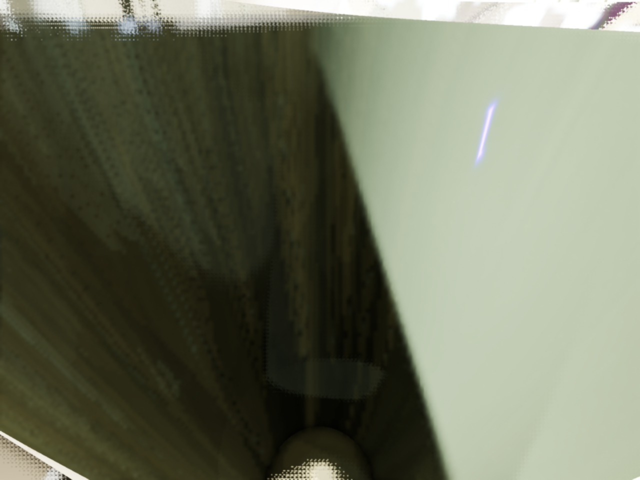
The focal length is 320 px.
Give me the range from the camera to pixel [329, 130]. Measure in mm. Estimated at 82 millimetres.
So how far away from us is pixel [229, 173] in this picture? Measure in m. Around 0.079 metres.
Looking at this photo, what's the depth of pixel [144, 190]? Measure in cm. It's 6.3 centimetres away.
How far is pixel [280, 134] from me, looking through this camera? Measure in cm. 8.1 centimetres, roughly.
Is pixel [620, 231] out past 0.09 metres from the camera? no
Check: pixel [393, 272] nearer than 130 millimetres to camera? yes
